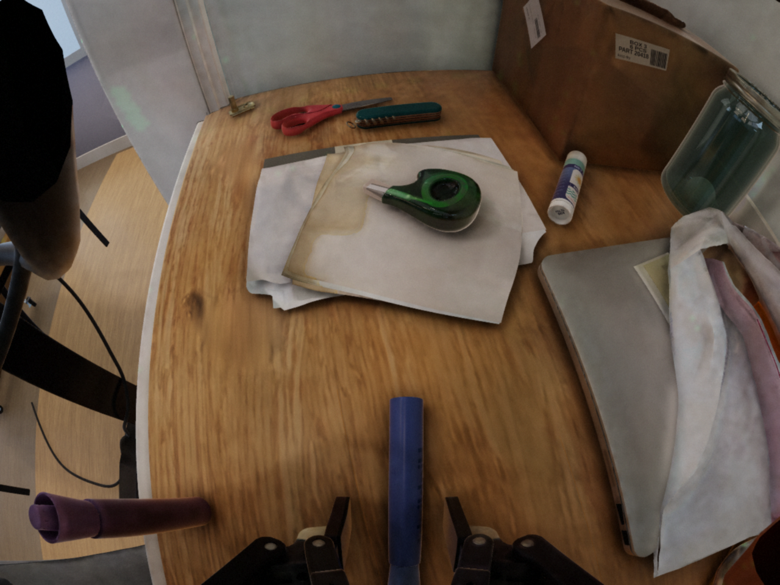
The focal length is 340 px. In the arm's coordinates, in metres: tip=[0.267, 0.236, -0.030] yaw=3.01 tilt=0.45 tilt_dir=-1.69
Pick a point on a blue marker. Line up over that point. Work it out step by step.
Blue marker: at (401, 434)
Spot straight below the gripper: (396, 509)
Gap right in the picture ≈ 0.003 m
Gap up in the picture ≈ 0.042 m
Picture right, in the arm's axes = (cos(yaw), sin(yaw)) = (cos(3.01), sin(3.01)) = (-0.991, 0.131)
Picture up, in the arm's axes = (-sin(yaw), cos(yaw)) = (-0.131, -0.991)
Move = gap right × picture right + gap up × picture up = 0.003 × (-0.991, 0.131) + 0.042 × (-0.131, -0.991) = (-0.008, -0.041) m
New position = tip + move = (0.267, 0.236) + (-0.008, -0.041) = (0.259, 0.195) m
Distance to move = √((-0.008)² + (-0.041)²) = 0.042 m
Already lined up (within 0.02 m)? 0.042 ≥ 0.02, so no
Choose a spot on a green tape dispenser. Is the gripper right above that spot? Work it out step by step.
Green tape dispenser: at (436, 190)
Spot straight below the gripper: (396, 509)
Gap right in the picture ≈ 0.029 m
Gap up in the picture ≈ 0.206 m
Picture right, in the arm's axes = (cos(yaw), sin(yaw)) = (cos(3.01), sin(3.01)) = (-0.991, 0.131)
Picture up, in the arm's axes = (-sin(yaw), cos(yaw)) = (-0.131, -0.991)
Move = gap right × picture right + gap up × picture up = 0.029 × (-0.991, 0.131) + 0.206 × (-0.131, -0.991) = (-0.056, -0.200) m
New position = tip + move = (0.267, 0.236) + (-0.056, -0.200) = (0.211, 0.036) m
Distance to move = √((-0.056)² + (-0.200)²) = 0.208 m
Lined up (within 0.02 m)? 0.208 ≥ 0.02, so no
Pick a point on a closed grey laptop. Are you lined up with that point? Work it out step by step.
Closed grey laptop: at (631, 280)
Spot straight below the gripper: (396, 509)
Gap right in the picture ≈ 0.177 m
Gap up in the picture ≈ 0.136 m
Picture right, in the arm's axes = (cos(yaw), sin(yaw)) = (cos(3.01), sin(3.01)) = (-0.991, 0.131)
Picture up, in the arm's axes = (-sin(yaw), cos(yaw)) = (-0.131, -0.991)
Move = gap right × picture right + gap up × picture up = 0.177 × (-0.991, 0.131) + 0.136 × (-0.131, -0.991) = (-0.193, -0.112) m
New position = tip + move = (0.267, 0.236) + (-0.193, -0.112) = (0.074, 0.124) m
Distance to move = √((-0.193)² + (-0.112)²) = 0.223 m
Lined up (within 0.02 m)? 0.223 ≥ 0.02, so no
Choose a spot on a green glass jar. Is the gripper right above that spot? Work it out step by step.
Green glass jar: at (726, 169)
Spot straight below the gripper: (396, 509)
Gap right in the picture ≈ 0.317 m
Gap up in the picture ≈ 0.224 m
Picture right, in the arm's axes = (cos(yaw), sin(yaw)) = (cos(3.01), sin(3.01)) = (-0.991, 0.131)
Picture up, in the arm's axes = (-sin(yaw), cos(yaw)) = (-0.131, -0.991)
Move = gap right × picture right + gap up × picture up = 0.317 × (-0.991, 0.131) + 0.224 × (-0.131, -0.991) = (-0.343, -0.180) m
New position = tip + move = (0.267, 0.236) + (-0.343, -0.180) = (-0.076, 0.056) m
Distance to move = √((-0.343)² + (-0.180)²) = 0.387 m
Lined up (within 0.02 m)? 0.387 ≥ 0.02, so no
